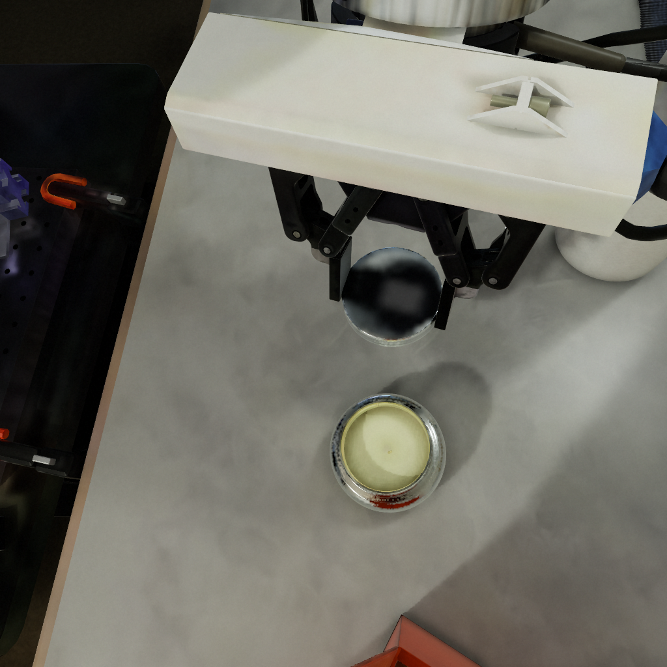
(1) I'd like to know the width of the silver container at [404, 469]. Spell it out.
Solution: Eight centimetres
(2) If I'm looking through this camera, how far away is the silver container at [404, 469]? Spell it out.
Solution: Thirty-five centimetres
(3) Report the point-to-point distance between the silver container at [404, 469] and the silver lid at [380, 286]. Spell it out.
Solution: Twelve centimetres
